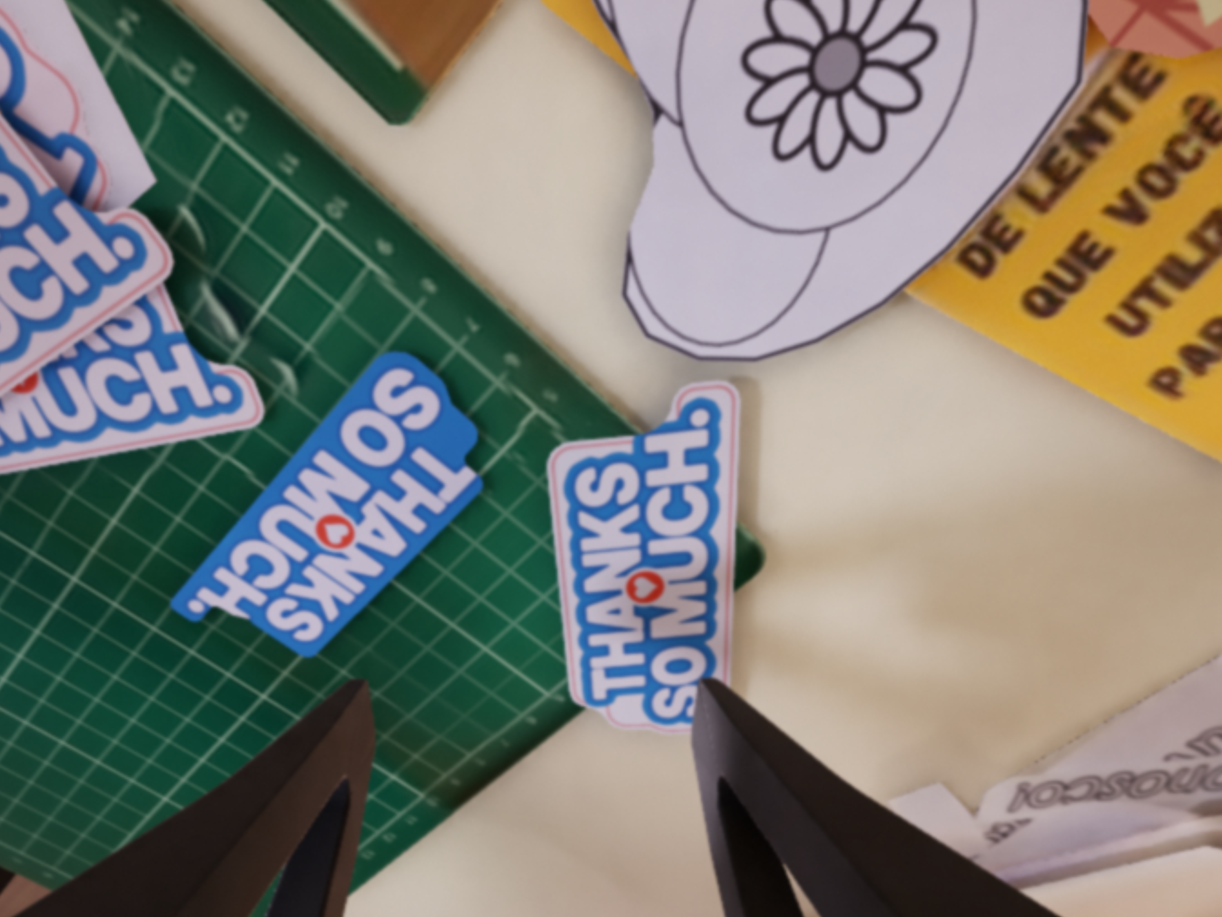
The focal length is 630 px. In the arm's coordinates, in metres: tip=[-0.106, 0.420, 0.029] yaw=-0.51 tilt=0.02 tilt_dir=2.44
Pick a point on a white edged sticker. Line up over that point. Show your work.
White edged sticker: pixel (638, 532)
Spot straight below the gripper: (536, 581)
Gap right in the image ≈ 0.021 m
Gap up in the image ≈ 0.014 m
Image right, in the arm's axes = (cos(yaw), sin(yaw)) = (cos(-0.51), sin(-0.51)) = (0.873, -0.488)
Image up, in the arm's axes = (-sin(yaw), cos(yaw)) = (0.488, 0.873)
Move = gap right * image right + gap up * image up = 0.021 * (0.873, -0.488) + 0.014 * (0.488, 0.873) = (0.025, 0.002) m
Target = tip + move = (-0.106, 0.420) + (0.025, 0.002) = (-0.081, 0.422) m
Distance to move = sqrt(0.025^2 + 0.002^2) = 0.025 m
Lined up already (within 0.02 m)? 0.025 >= 0.02, so no
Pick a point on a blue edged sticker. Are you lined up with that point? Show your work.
Blue edged sticker: pixel (296, 552)
Spot straight below the gripper: (536, 581)
Gap right in the image ≈ -0.052 m
Gap up in the image ≈ 0.009 m
Image right, in the arm's axes = (cos(yaw), sin(yaw)) = (cos(-0.51), sin(-0.51)) = (0.873, -0.488)
Image up, in the arm's axes = (-sin(yaw), cos(yaw)) = (0.488, 0.873)
Move = gap right * image right + gap up * image up = -0.052 * (0.873, -0.488) + 0.009 * (0.488, 0.873) = (-0.041, 0.033) m
Target = tip + move = (-0.106, 0.420) + (-0.041, 0.033) = (-0.147, 0.453) m
Distance to move = sqrt((-0.041)^2 + 0.033^2) = 0.053 m
Lined up (within 0.02 m)? 0.053 >= 0.02, so no
